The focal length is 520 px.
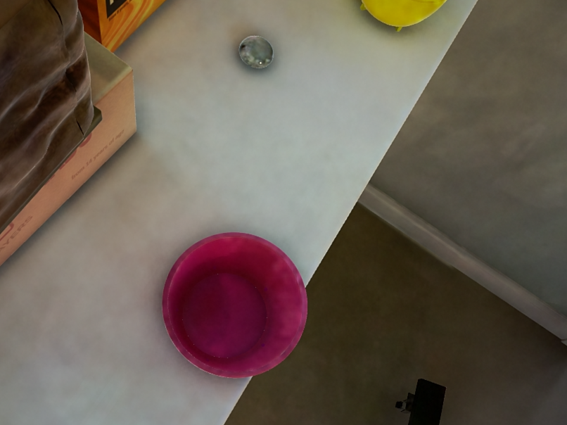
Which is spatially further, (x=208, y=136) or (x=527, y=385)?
(x=527, y=385)

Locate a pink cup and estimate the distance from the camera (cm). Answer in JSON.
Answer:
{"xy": [219, 296], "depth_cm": 23.8}

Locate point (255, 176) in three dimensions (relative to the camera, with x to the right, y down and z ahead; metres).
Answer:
(-0.015, -0.018, 0.266)

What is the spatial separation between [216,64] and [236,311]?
13.4 centimetres

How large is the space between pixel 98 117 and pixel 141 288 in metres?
0.085

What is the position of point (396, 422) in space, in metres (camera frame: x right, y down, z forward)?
(0.293, 0.546, 1.337)

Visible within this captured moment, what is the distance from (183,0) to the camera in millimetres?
292

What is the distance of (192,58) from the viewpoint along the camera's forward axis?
28.1 cm

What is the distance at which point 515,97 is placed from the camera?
38.72 inches

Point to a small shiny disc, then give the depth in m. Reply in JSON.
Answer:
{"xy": [249, 47], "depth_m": 0.283}

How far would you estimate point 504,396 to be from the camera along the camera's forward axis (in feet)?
4.716

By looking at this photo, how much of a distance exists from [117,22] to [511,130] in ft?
3.152

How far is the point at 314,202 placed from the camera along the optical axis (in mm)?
270

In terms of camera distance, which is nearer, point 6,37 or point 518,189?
point 6,37

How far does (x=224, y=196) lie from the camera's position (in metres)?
0.258

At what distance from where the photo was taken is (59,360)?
214 mm

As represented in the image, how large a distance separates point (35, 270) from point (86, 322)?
0.104 feet

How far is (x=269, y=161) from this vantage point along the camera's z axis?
272 millimetres
